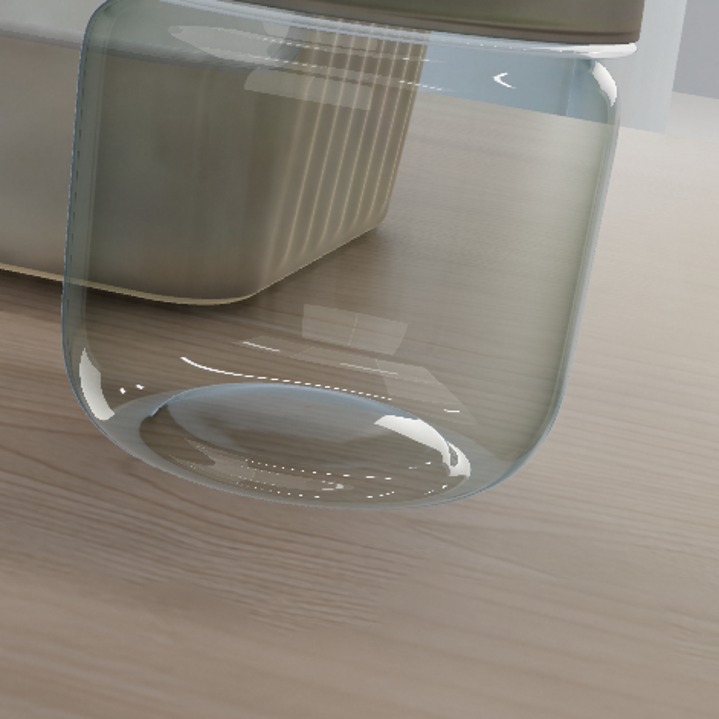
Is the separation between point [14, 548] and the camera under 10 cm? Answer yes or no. no
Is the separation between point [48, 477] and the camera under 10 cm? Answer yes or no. no
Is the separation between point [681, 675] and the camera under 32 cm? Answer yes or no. yes
